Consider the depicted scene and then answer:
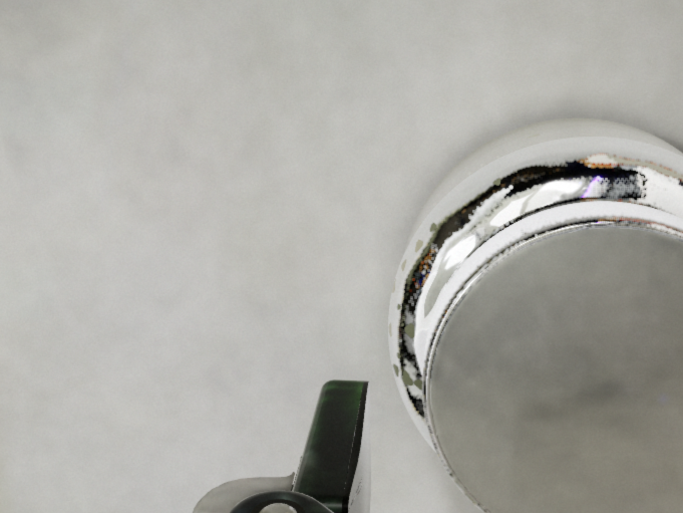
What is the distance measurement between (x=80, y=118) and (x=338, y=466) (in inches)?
5.42

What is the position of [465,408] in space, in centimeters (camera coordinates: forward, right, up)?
(17.8, 2.2, -2.7)

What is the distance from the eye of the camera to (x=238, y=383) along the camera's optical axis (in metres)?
0.252

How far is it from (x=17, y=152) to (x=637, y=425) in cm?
15.3

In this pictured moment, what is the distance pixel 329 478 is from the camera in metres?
0.125

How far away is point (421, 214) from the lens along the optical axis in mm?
220

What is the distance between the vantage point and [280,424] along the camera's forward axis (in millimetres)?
254

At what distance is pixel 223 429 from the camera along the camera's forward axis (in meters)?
0.256

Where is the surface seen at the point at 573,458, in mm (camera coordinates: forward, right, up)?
(179, 41, -36)

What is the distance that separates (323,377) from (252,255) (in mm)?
35

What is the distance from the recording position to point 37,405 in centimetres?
26.0

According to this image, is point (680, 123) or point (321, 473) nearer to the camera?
point (321, 473)

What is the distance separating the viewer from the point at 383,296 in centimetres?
24.1

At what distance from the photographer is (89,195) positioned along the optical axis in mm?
242

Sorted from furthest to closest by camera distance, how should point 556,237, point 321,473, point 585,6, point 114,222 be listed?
point 114,222 > point 585,6 > point 556,237 > point 321,473

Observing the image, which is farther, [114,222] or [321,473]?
[114,222]

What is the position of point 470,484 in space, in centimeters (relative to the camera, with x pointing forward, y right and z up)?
(18.2, 2.3, -4.1)

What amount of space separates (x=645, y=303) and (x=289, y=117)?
0.097m

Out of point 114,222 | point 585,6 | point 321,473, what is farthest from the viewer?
point 114,222

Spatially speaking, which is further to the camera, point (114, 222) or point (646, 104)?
point (114, 222)

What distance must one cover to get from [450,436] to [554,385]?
0.021 metres

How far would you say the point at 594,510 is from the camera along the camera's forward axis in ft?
0.594

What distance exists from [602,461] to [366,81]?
0.323ft
